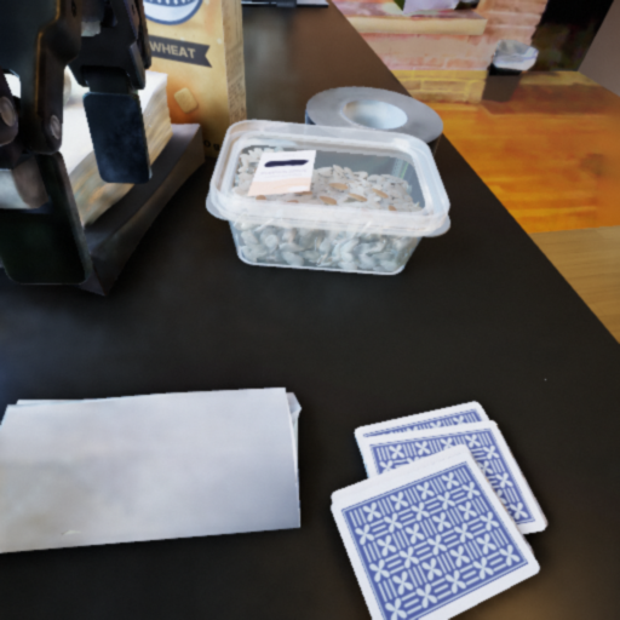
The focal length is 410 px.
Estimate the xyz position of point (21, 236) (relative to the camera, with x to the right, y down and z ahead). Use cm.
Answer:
(-7.8, -2.0, 11.0)

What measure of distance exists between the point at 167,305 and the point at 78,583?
6.90 inches

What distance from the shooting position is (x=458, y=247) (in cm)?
38.5

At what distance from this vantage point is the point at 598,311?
1.40 m

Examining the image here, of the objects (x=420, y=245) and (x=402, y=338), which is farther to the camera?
(x=420, y=245)

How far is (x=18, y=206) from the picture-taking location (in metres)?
0.10

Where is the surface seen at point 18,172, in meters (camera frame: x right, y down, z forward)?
(-0.065, -0.031, 0.091)

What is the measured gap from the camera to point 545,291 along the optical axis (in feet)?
1.17

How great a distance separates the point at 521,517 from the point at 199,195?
1.206ft

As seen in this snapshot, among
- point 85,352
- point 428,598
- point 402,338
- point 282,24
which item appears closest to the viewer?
point 428,598

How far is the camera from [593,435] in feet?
0.87

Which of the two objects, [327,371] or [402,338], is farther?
[402,338]

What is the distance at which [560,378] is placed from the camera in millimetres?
294

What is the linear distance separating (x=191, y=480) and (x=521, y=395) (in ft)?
0.72

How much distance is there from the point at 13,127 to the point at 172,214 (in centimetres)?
31.3

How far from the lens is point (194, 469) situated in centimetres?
21.8

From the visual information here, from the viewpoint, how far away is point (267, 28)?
0.79 metres
